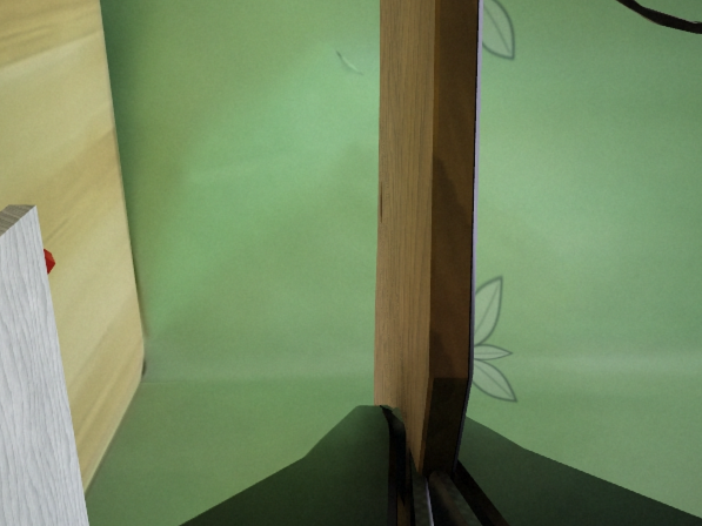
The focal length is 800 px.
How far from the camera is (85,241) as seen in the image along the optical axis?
2.064 feet

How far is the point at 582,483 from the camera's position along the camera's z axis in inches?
2.36

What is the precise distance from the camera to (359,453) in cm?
7.2

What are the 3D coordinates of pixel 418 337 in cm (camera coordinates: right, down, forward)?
(0.5, 0.6, 6.4)

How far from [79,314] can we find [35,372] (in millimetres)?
347

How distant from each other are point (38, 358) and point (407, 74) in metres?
0.24

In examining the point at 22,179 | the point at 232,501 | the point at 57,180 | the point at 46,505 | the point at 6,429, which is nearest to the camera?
the point at 232,501

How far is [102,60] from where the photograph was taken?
670 mm

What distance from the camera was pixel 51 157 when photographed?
0.56 metres

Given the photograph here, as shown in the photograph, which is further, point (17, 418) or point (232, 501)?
point (17, 418)

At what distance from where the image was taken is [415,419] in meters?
0.07

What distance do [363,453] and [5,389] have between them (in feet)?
0.72

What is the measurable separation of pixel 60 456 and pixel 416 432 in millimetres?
276

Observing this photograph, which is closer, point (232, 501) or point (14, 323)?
point (232, 501)

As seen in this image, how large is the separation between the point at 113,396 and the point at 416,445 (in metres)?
0.68

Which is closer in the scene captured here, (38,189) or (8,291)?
(8,291)

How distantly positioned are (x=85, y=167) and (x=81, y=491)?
356 millimetres

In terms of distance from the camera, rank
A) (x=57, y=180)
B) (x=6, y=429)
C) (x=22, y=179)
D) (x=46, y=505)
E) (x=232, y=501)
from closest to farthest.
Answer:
(x=232, y=501)
(x=6, y=429)
(x=46, y=505)
(x=22, y=179)
(x=57, y=180)

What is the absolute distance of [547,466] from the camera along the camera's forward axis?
0.07m

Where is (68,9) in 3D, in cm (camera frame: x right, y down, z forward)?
(-20.8, -18.7, 59.1)

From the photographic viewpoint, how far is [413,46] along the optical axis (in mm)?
69

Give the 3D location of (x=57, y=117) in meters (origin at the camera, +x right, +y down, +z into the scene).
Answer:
(-0.209, -0.103, 0.569)

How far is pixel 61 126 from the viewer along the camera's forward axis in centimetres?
57.8
